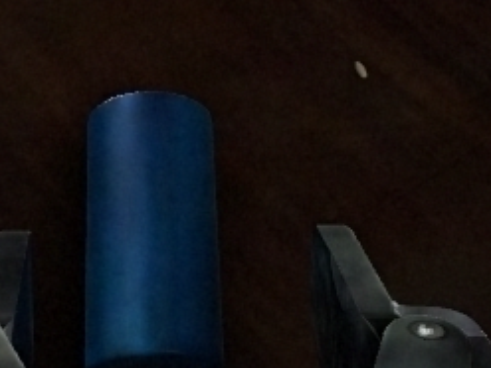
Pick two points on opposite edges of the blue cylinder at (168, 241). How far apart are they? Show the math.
Real span ~ 2.8 cm
Edges: (87, 241), (217, 241)
Span in pixels = 217 - 87 = 130 px
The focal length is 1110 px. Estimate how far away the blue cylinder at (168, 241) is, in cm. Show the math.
Distance from the camera = focal length * real span / span in pixels = 1110 * 2.8 / 130 = 23.9 cm
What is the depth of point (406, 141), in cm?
27.5
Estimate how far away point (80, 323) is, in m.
0.25
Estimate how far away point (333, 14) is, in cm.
29.4
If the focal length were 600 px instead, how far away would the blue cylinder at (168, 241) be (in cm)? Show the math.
Distance from the camera = focal length * real span / span in pixels = 600 * 2.8 / 130 = 12.9 cm
